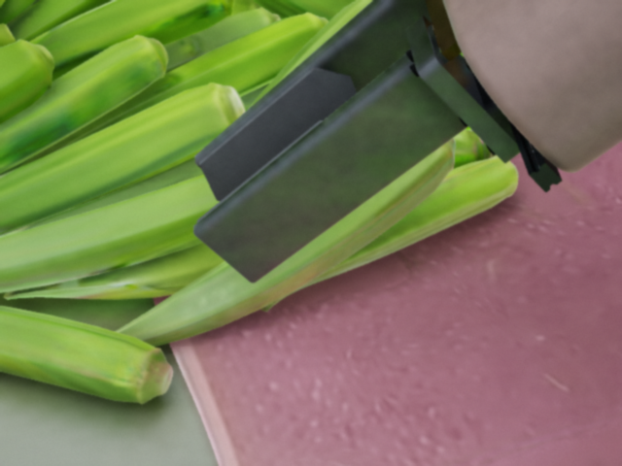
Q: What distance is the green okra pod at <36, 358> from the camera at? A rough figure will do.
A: 47 cm
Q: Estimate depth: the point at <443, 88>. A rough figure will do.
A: 35 cm
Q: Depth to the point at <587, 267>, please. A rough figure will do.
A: 55 cm
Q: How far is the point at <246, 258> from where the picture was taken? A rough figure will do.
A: 40 cm
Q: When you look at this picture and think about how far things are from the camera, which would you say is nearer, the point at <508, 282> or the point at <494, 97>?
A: the point at <494, 97>
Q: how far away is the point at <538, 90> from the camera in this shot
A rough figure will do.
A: 32 cm
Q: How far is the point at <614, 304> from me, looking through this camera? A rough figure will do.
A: 53 cm
